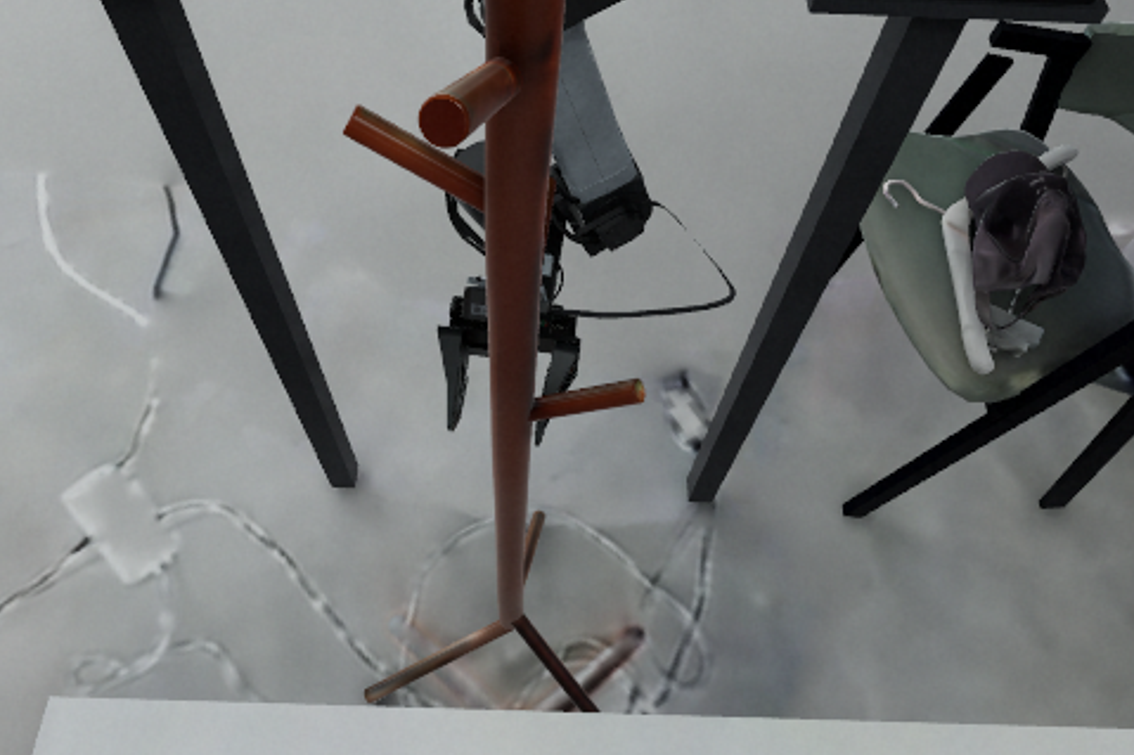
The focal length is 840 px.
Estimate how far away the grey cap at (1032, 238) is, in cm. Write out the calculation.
Actual span ≈ 15.2 cm
Edge pixels: (973, 244), (1086, 233)
Apparent span = √((1086 - 973)² + (244 - 233)²) = 114 px
Distance = focal length · actual span / apparent span = 840 · 15.2 / 114 = 112.0 cm
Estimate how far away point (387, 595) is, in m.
1.38
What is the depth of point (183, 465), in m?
1.50
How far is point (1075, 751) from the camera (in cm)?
58.7
